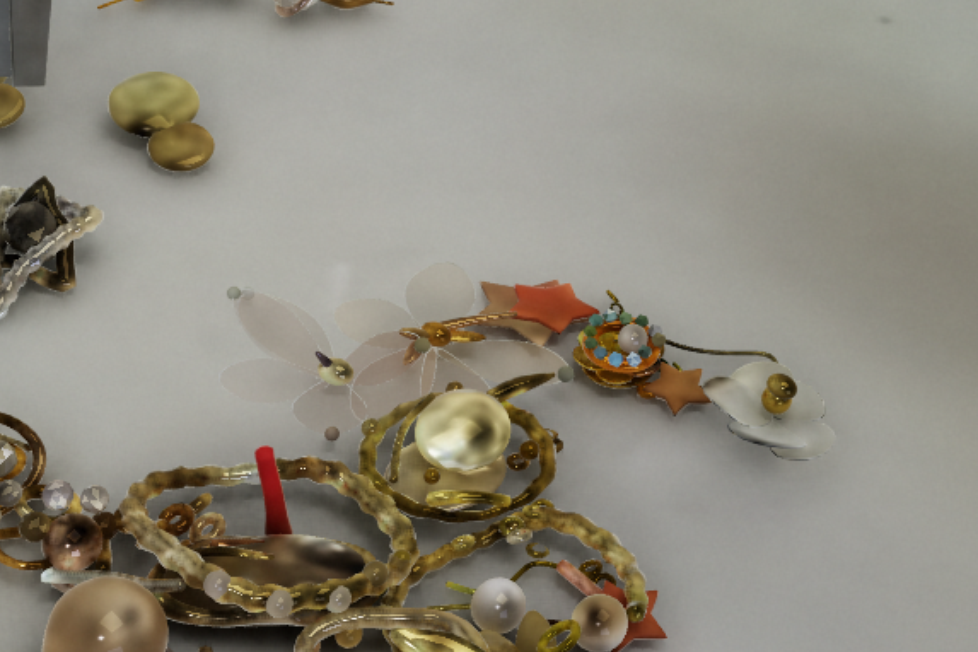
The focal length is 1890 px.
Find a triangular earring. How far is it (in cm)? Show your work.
Pixel: (34, 221)
Edge pixels: (4, 317), (56, 190)
Size in pixels = √((56 - 4)² + (317 - 190)²) = 137 px
Physical size ≈ 2.2 cm
Depth = focal length · physical size / size in pixels = 1890 · 2.2 / 137 = 30.4 cm
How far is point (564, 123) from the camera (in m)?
0.359
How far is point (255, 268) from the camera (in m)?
0.303
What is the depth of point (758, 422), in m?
0.283
